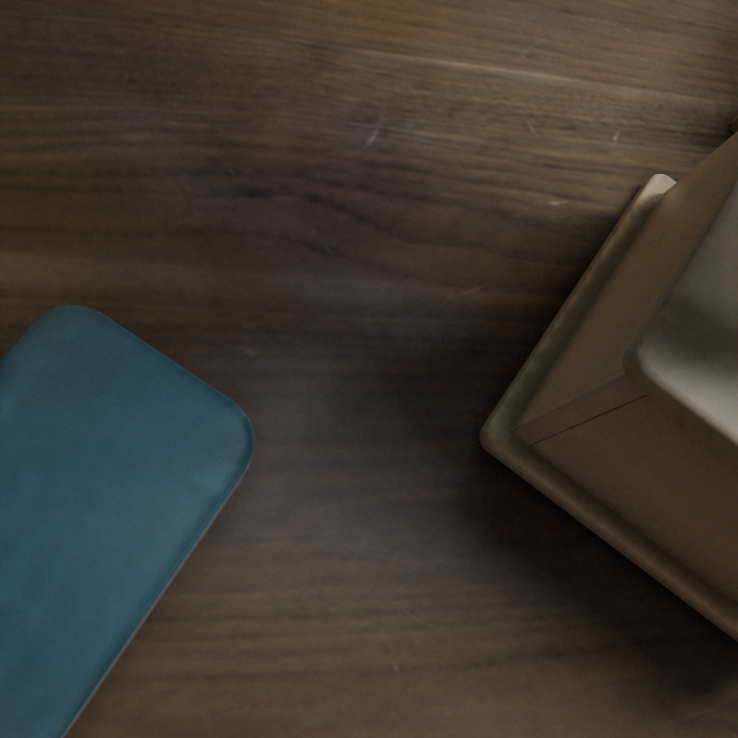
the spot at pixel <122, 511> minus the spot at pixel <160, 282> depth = -7.0 centimeters
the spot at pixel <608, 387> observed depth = 22.3 centimeters
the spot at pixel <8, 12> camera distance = 30.1 centimeters
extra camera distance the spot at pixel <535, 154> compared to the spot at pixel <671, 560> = 4.9 centimeters
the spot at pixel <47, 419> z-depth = 21.8 centimeters
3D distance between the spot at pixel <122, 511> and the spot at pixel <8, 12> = 20.9 centimeters
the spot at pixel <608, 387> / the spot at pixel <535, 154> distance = 15.1 centimeters
